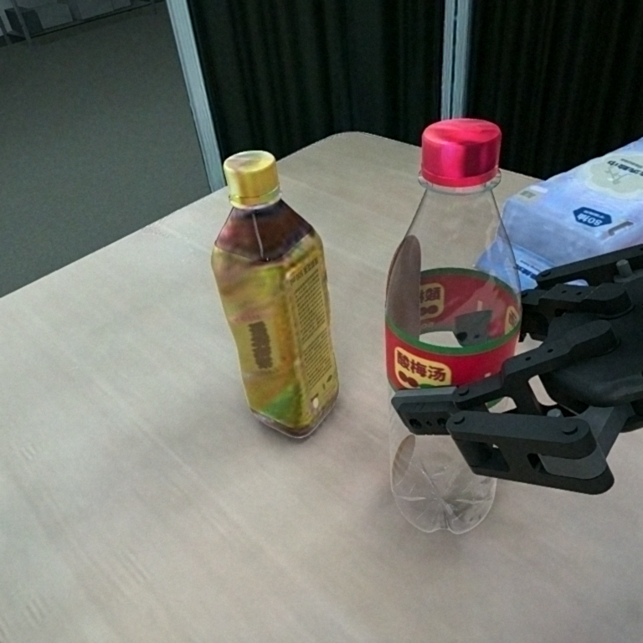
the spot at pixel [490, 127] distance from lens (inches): 8.8
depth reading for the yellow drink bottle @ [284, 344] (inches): 14.7
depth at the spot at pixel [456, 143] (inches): 8.4
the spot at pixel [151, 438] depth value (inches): 18.1
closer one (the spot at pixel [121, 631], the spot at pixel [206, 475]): spot at pixel [121, 631]
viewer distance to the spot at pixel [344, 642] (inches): 12.9
